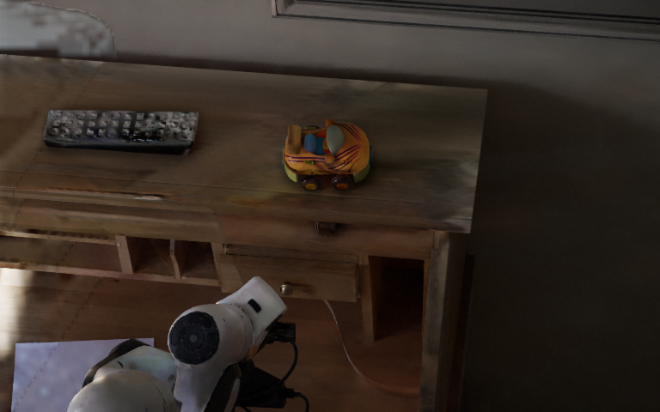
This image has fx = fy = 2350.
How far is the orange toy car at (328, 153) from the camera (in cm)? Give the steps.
Real size: about 12.4 cm
Edges: (282, 155), (371, 153)
Apparent size = sqrt((371 - 282)^2 + (155 - 153)^2) = 89 px
Distance from the camera = focal length * real size / apparent size = 2350 * 12.4 / 89 = 327.4 cm
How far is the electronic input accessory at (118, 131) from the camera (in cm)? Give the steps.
Real size: about 21.9 cm
Edges: (44, 131), (195, 133)
Apparent size = sqrt((195 - 44)^2 + (133 - 131)^2) = 151 px
Distance from the camera = focal length * real size / apparent size = 2350 * 21.9 / 151 = 340.8 cm
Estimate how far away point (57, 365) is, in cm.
363.0
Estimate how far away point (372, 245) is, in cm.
329.2
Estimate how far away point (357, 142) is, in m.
3.258
